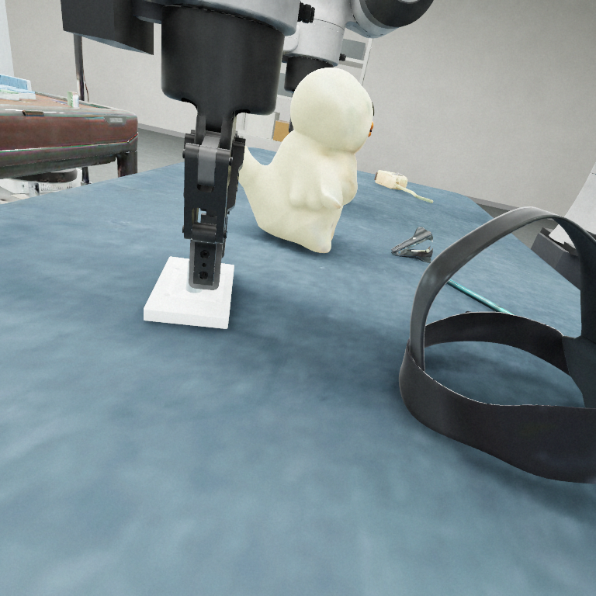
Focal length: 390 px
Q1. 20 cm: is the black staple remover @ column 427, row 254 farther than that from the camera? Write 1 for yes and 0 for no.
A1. 1

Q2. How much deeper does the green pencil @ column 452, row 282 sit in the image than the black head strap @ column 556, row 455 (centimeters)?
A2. 26.2 cm

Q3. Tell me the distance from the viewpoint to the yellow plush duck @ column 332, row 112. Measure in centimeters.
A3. 40.1 cm

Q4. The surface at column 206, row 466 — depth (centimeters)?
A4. 18.1 cm

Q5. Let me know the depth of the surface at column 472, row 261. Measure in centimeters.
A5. 57.4 cm

